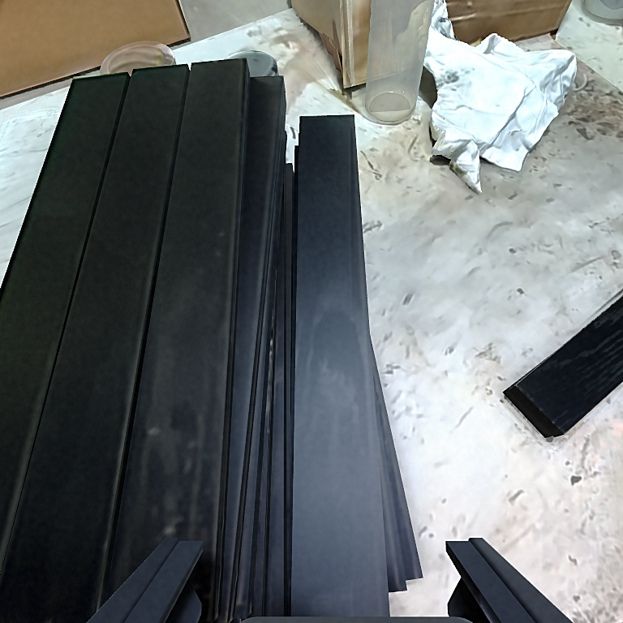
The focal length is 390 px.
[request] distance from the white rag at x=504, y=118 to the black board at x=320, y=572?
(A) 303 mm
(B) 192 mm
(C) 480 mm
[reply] (C)
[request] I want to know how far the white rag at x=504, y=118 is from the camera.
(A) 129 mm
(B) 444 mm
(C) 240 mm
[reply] (B)
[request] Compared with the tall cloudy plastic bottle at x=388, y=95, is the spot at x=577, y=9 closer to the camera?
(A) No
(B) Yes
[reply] (A)
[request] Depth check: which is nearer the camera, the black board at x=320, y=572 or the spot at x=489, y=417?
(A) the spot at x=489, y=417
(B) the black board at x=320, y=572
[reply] (B)
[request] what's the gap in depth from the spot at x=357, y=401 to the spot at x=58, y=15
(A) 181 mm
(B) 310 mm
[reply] (B)
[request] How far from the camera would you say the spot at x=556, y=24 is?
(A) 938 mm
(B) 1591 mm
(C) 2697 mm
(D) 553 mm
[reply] (D)
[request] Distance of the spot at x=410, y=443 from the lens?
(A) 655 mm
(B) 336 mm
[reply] (B)
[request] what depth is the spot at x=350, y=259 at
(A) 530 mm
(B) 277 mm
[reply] (B)
